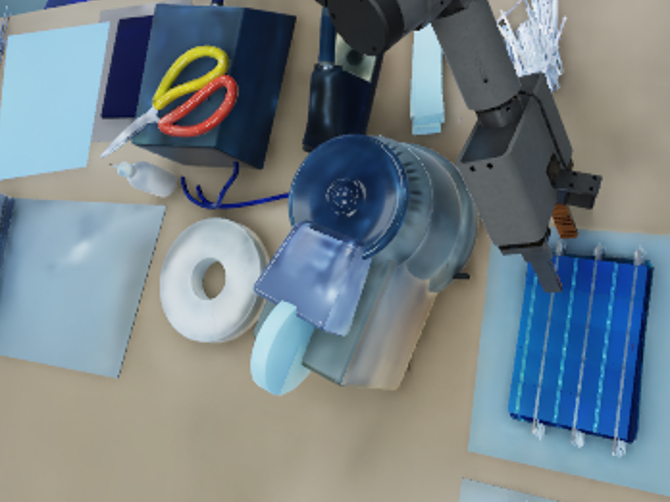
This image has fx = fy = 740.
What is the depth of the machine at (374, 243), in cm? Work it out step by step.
Actual span ≈ 24.2 cm
Opposite edges: (326, 378), (411, 144)
Span in the image = √((411 - 326)² + (378 - 144)²) = 249 px
Distance = focal length × actual span / span in the image = 740 × 24.2 / 249 = 71.9 cm
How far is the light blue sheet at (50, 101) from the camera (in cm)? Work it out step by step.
Actual span ≈ 23.8 cm
Opposite edges: (44, 172), (58, 29)
Span in the image = √((58 - 44)² + (172 - 29)²) = 144 px
Distance = focal length × actual span / span in the image = 740 × 23.8 / 144 = 122.3 cm
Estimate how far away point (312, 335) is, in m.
0.727
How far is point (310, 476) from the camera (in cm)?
82.7
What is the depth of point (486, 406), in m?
0.750
